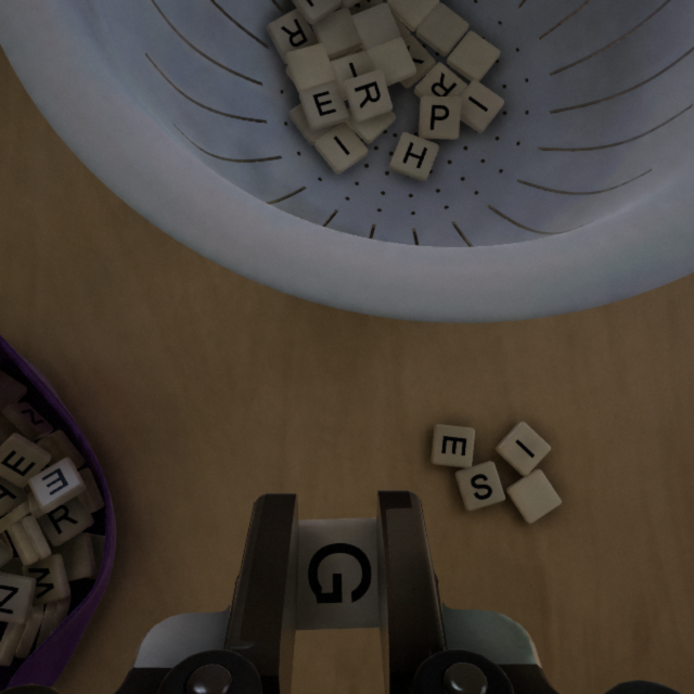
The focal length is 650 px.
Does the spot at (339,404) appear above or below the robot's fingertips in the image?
Above
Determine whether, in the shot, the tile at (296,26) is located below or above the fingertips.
Above
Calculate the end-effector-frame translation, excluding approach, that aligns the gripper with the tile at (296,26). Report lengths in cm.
Left 2.3 centimeters, up 10.6 centimeters
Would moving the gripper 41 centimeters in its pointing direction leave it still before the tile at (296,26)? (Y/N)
N
